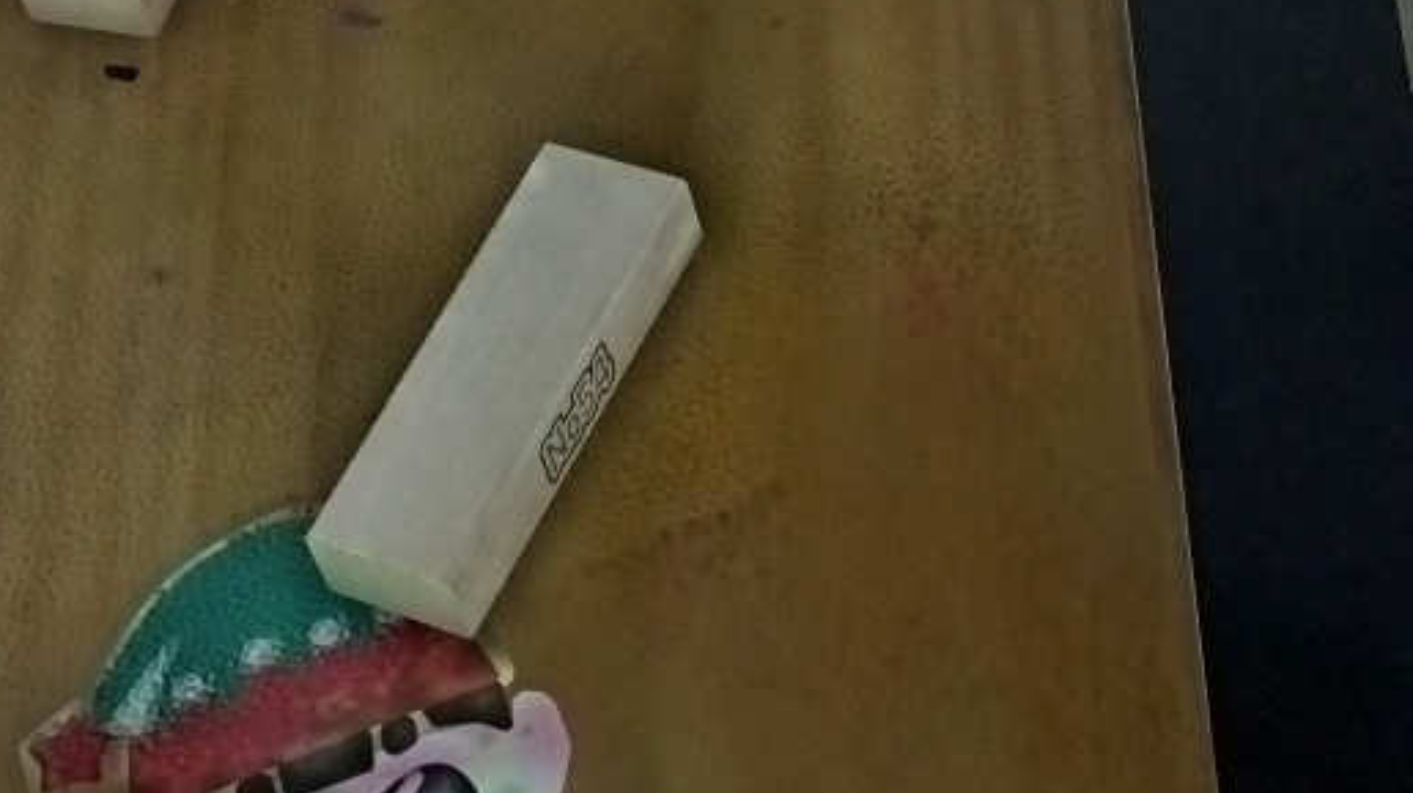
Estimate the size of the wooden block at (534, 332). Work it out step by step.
True size ≈ 7.7 cm
Opposite edges: (378, 605), (631, 164)
Apparent size = √((631 - 378)² + (605 - 164)²) = 508 px
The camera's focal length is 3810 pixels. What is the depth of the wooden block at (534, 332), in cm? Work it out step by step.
Distance from the camera = focal length · true size / apparent size = 3810 · 7.7 / 508 = 57.8 cm
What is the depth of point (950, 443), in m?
0.540
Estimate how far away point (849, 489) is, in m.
0.540
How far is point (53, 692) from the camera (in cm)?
55.3
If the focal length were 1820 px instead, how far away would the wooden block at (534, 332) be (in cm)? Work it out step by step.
Distance from the camera = focal length · true size / apparent size = 1820 · 7.7 / 508 = 27.6 cm
